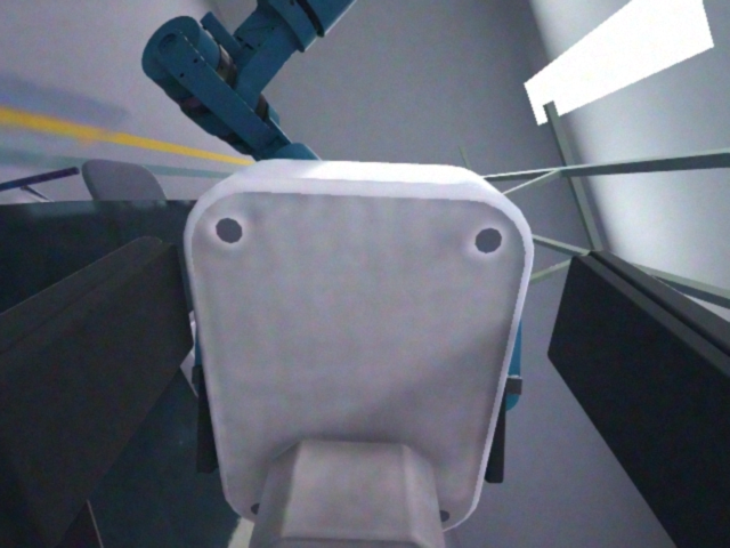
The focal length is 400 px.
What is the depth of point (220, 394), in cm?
8.0
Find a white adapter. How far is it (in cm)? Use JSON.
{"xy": [402, 262], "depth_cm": 6.7}
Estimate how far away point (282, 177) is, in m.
0.064
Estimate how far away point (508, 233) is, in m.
0.065
